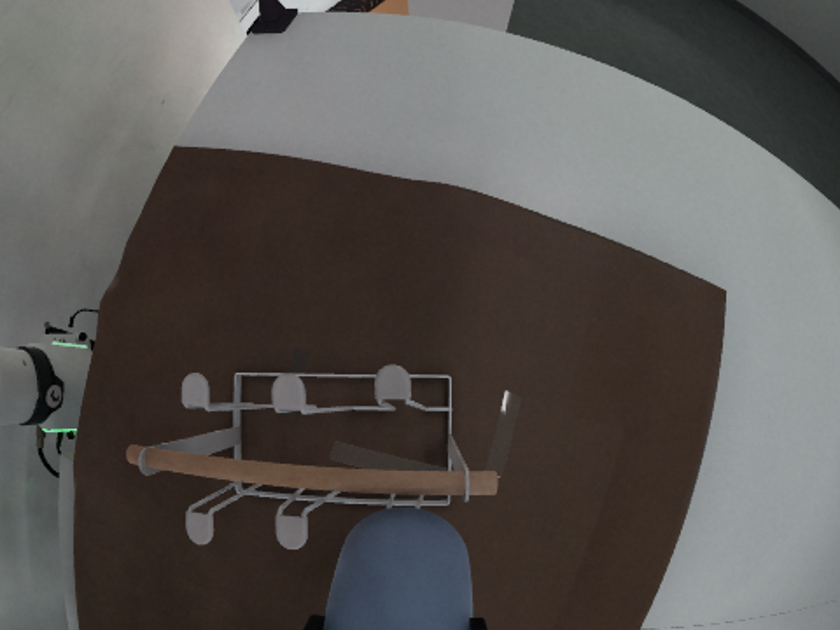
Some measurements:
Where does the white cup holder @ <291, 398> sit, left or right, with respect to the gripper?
Left.
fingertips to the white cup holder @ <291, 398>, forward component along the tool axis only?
About 8.6 centimetres.
